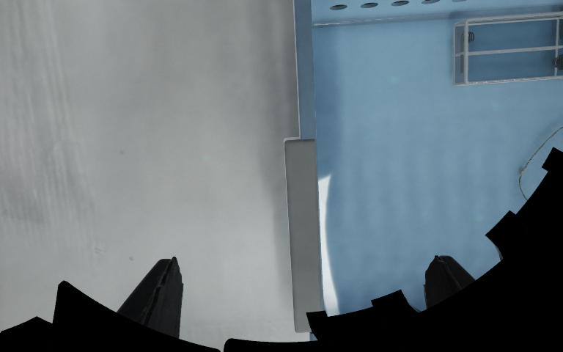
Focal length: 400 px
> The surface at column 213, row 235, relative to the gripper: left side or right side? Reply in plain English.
Going by the photo, left.
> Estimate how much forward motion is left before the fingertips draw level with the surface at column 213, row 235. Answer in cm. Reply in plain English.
8.9 centimetres from the fingertips.
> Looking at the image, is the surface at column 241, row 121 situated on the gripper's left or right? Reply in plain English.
Left for the surface at column 241, row 121.
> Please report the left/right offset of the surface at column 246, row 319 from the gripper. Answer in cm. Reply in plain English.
Best guess: 2.9 centimetres left.
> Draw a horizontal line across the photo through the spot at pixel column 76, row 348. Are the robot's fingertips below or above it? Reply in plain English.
In the photo, the robot's fingertips are above the spot at pixel column 76, row 348.
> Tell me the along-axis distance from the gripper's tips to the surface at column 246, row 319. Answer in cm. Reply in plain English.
6.0 centimetres or so.
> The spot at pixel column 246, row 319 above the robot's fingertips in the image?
No.
